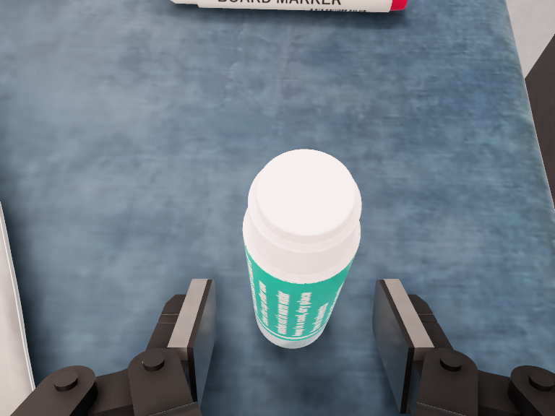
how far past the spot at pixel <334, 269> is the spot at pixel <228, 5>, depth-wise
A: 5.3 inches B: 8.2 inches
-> A
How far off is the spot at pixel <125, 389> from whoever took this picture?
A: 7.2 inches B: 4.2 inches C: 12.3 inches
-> B
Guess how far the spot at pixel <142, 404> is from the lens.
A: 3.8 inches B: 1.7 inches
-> A
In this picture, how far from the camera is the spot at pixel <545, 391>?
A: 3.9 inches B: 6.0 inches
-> A
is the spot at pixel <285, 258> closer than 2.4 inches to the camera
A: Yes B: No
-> B
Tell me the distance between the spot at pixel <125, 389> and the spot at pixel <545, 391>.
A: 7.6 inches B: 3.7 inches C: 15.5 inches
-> B
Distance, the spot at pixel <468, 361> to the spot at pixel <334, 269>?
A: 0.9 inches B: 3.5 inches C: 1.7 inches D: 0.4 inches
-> C
